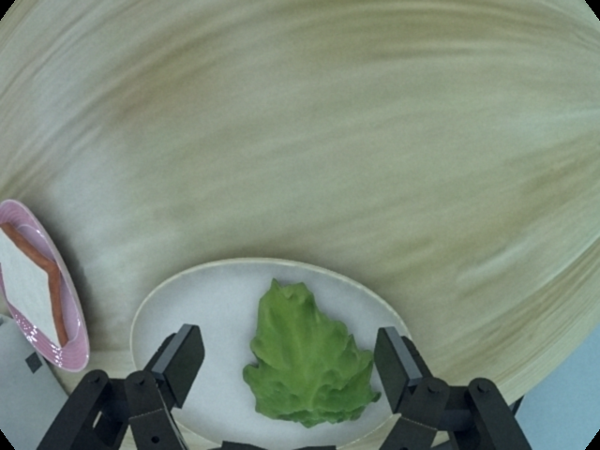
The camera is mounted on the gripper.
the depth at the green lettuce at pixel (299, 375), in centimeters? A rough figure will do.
15cm.

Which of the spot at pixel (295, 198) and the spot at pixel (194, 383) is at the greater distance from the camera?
The spot at pixel (194, 383).

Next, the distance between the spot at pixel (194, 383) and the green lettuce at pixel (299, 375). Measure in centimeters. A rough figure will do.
10cm.

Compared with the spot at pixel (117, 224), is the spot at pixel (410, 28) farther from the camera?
No.

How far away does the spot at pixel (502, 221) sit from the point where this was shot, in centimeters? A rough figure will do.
15cm.

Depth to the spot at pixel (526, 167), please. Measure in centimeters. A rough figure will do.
14cm.

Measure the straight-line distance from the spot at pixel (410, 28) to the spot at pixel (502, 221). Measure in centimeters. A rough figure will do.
16cm.

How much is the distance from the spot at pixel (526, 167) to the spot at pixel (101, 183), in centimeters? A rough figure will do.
33cm.

